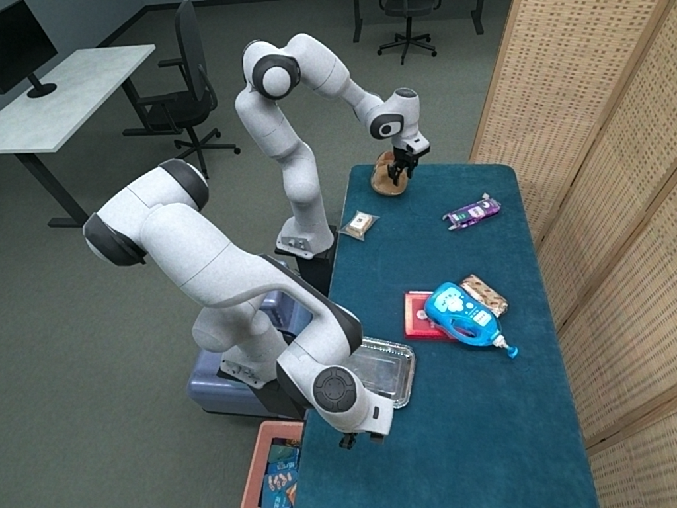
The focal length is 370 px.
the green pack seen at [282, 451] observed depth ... 1.50 meters
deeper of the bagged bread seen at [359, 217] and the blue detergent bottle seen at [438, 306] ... the bagged bread
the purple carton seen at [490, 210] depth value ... 1.44 meters
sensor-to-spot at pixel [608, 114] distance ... 1.44 meters
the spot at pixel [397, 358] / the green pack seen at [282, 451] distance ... 0.72 meters
